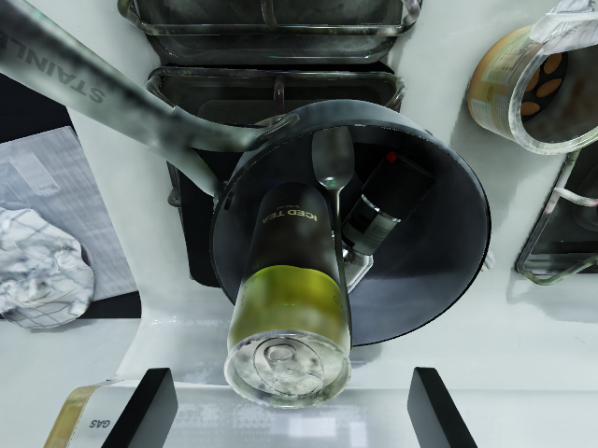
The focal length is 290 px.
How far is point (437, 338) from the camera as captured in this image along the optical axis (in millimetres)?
353

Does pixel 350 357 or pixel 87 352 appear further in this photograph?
pixel 87 352

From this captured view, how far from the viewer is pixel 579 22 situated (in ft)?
0.546

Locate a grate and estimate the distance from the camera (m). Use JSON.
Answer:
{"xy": [130, 16], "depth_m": 0.203}

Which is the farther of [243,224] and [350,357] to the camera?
[350,357]

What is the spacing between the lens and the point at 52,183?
0.466 meters

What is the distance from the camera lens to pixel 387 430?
23.9cm

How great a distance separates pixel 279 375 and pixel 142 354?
0.925ft

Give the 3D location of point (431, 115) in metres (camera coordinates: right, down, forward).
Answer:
(0.120, -0.099, 0.262)

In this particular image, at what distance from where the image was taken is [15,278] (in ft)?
1.628

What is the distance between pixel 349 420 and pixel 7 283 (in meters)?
0.612

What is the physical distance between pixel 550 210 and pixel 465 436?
0.322 meters

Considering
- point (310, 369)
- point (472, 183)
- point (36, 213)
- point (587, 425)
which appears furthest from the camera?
point (36, 213)

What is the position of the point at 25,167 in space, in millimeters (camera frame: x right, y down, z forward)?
(-429, -89, 452)

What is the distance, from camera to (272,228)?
17.1 cm

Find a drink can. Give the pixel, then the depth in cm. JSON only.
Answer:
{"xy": [298, 292], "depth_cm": 12.3}

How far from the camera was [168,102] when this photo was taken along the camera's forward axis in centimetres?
22.3

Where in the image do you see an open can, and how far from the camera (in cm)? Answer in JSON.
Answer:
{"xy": [489, 98], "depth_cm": 21.9}

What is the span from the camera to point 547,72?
236 millimetres

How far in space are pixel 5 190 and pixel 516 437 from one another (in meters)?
0.738
